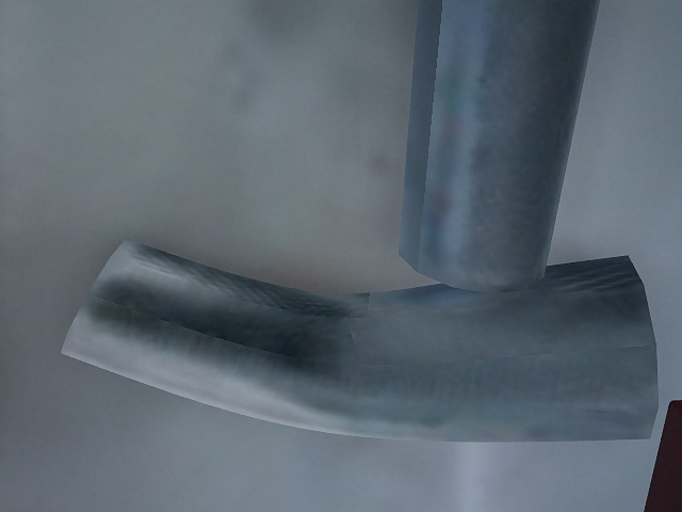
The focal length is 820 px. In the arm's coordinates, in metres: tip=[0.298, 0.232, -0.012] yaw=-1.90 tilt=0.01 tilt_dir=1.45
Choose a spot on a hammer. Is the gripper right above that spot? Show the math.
Hammer: pixel (517, 111)
Spot straight below the gripper: (319, 159)
Offset right in the picture ≈ 0.037 m
Offset up in the picture ≈ 0.023 m
Picture right, in the arm's axes = (cos(yaw), sin(yaw)) = (cos(-1.90), sin(-1.90)) = (-0.323, -0.946)
Picture up, in the arm's axes = (-sin(yaw), cos(yaw)) = (0.946, -0.323)
Move = offset right × picture right + offset up × picture up = 0.037 × (-0.323, -0.946) + 0.023 × (0.946, -0.323) = (0.010, -0.042) m
Target = tip + move = (0.298, 0.232) + (0.010, -0.042) = (0.308, 0.190) m
Length of the move = √(0.010² + (-0.042)²) = 0.043 m
Lined up (within 0.02 m)? 0.043 ≥ 0.02, so no
